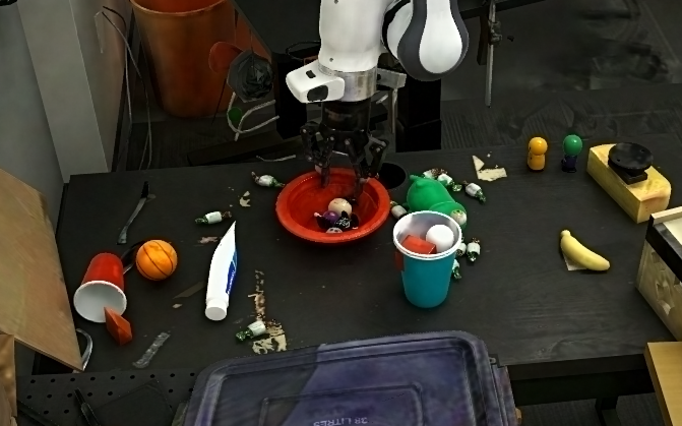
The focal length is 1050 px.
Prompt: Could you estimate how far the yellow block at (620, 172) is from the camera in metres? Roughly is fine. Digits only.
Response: 1.7

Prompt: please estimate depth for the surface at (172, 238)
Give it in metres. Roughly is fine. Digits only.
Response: 1.7

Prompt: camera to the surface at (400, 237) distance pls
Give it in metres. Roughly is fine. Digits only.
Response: 1.5

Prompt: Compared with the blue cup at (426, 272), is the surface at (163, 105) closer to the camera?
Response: No.

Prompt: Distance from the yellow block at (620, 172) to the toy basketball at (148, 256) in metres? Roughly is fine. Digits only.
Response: 0.8

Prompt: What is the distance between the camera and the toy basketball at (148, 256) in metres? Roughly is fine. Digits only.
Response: 1.5

